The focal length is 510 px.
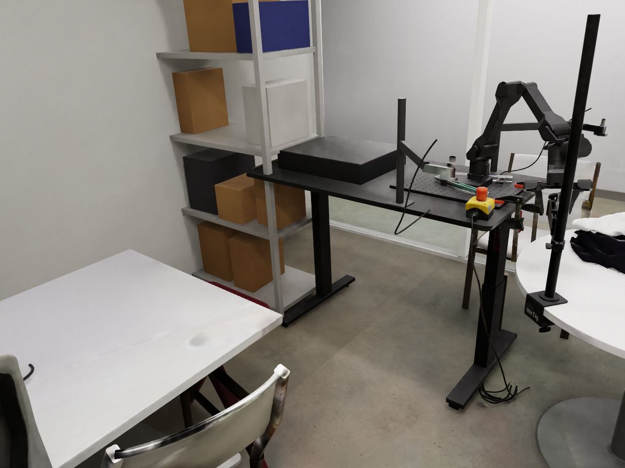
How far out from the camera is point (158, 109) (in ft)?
8.60

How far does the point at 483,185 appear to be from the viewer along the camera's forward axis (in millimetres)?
1935

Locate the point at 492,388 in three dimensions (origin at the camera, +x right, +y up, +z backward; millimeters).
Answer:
(771, -662, -2158)

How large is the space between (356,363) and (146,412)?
1.37 m

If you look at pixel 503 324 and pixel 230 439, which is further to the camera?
pixel 503 324

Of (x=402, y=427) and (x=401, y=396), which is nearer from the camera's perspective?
(x=402, y=427)

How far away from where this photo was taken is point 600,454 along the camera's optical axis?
1.81 meters

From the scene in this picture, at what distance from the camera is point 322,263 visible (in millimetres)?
2719

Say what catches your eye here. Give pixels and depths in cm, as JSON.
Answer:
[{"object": "yellow emergency stop box", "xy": [471, 206], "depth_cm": 170.2}, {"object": "white cloth", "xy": [608, 226], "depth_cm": 168.9}]

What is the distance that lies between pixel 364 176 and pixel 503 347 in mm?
1027

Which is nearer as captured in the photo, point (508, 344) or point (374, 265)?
point (508, 344)

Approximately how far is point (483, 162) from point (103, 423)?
1531 mm

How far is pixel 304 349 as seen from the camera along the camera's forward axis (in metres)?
2.46

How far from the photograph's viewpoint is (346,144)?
2.39 meters

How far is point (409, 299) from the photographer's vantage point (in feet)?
9.33

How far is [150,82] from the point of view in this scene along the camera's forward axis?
2.55 meters

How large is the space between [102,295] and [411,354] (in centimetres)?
143.8

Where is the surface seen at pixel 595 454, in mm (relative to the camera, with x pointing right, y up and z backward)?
(1017, -794, -1816)
